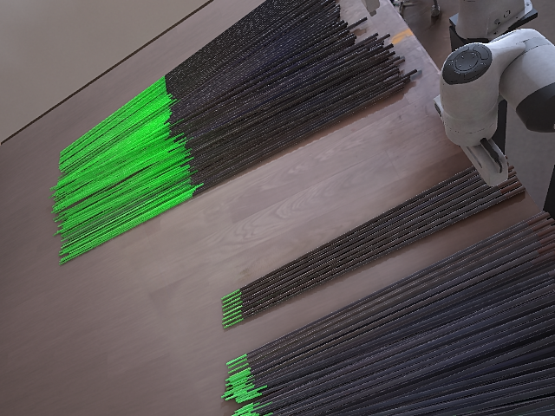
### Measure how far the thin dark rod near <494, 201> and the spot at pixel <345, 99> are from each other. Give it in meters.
0.62 m.

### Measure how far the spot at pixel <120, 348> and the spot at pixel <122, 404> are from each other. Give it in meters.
0.19 m.

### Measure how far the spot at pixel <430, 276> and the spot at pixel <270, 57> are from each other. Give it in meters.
1.16 m.

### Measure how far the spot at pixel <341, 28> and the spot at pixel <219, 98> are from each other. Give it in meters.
0.59 m.

